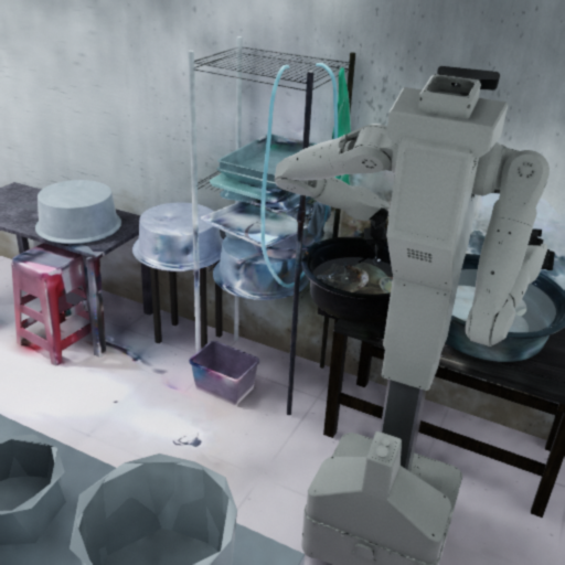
Question: Where along the depth axis is the pole @ x=289, y=404, counting from the camera?
Answer: Roughly 10.4 feet

Question: I'd like the distance from the camera to the spot at pixel x=371, y=468.
Answer: Roughly 7.0 feet

Question: How far does the camera sit from the spot at pixel x=331, y=477?
Answer: Roughly 7.8 feet

Question: Distance of the spot at pixel x=108, y=484 from the lens?
Answer: Roughly 4.8 feet

